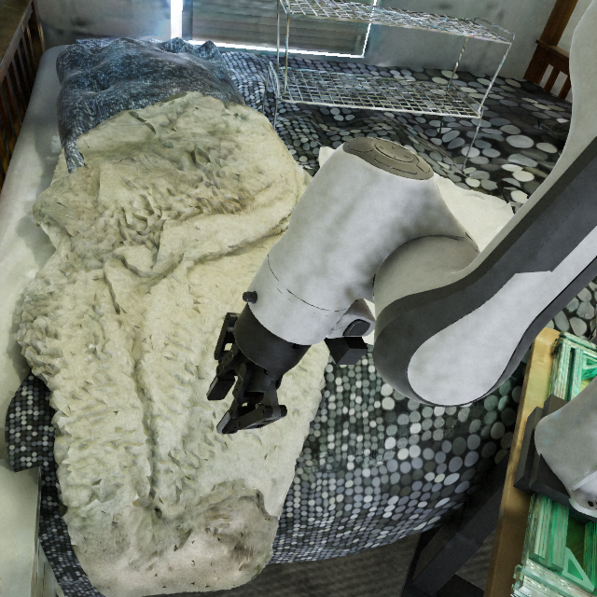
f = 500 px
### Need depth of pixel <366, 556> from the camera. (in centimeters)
About 132.4 cm

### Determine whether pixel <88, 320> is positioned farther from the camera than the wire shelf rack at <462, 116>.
Nope

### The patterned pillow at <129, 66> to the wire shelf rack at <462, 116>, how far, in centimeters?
About 85.1 cm

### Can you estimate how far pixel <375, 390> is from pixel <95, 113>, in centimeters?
About 83.6 cm

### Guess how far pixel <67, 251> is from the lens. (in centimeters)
About 82.5 cm

